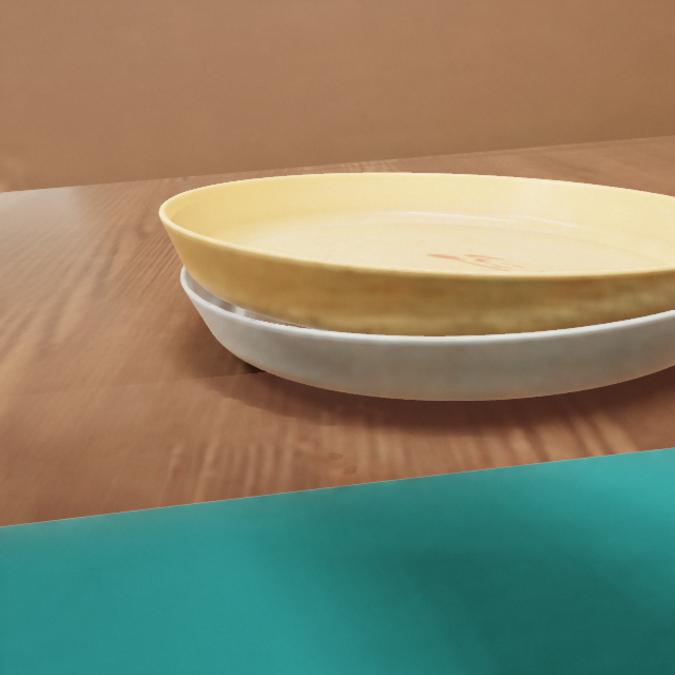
What depth does the camera see the white plate at (365, 354) at in millimetres? Format: JSON

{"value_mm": 181}

What depth does the camera see point (33, 292) at in millimetres? Format: JSON

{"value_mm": 334}

What depth does the camera see point (613, 24) at in millimetres? Format: JSON

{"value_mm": 605}

